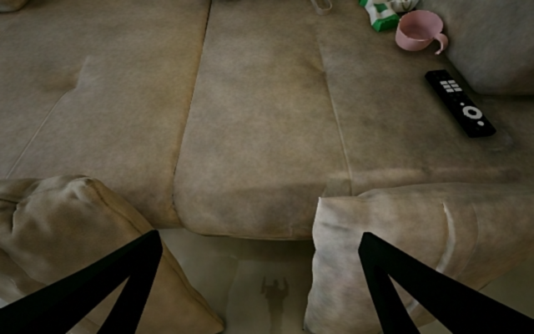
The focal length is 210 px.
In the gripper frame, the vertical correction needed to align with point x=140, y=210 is 15.2 cm down.
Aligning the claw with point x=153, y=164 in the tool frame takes 19.1 cm left and 8.4 cm down.
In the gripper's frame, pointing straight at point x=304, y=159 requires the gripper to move down.
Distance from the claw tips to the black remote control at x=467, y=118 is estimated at 44.3 cm.
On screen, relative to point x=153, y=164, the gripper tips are lower.
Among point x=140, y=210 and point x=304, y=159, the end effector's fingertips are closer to point x=304, y=159.
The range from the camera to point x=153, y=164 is 37.3 cm.
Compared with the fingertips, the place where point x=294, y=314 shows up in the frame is lower.
